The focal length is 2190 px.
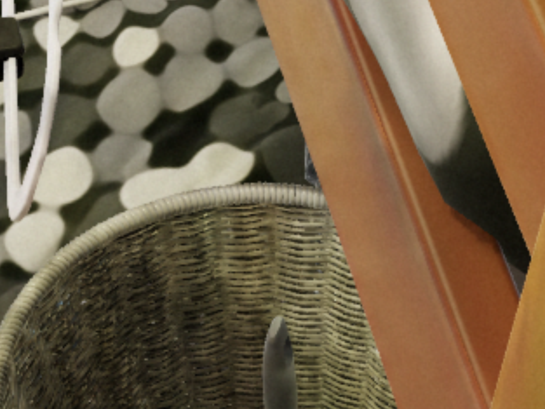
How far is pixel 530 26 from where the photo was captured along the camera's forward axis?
1.849ft

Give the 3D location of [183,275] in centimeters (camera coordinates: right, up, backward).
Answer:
(-5.4, -4.3, -132.4)

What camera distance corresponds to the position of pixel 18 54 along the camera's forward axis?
99.3 centimetres

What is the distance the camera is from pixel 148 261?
130.5cm

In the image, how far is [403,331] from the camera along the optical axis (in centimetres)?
74.6

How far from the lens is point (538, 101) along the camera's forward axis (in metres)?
0.567

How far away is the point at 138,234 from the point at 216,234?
0.052 meters

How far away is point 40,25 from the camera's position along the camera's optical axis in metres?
1.720

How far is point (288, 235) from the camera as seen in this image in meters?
1.309

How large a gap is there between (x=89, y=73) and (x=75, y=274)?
440mm

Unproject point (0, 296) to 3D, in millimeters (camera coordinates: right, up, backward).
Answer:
(-190, -65, -1528)

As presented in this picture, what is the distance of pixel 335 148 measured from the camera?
0.795 metres

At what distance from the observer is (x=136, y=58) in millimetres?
1686

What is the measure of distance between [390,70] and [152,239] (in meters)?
0.591

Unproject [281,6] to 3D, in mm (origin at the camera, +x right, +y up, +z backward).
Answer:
(3, 76, -840)
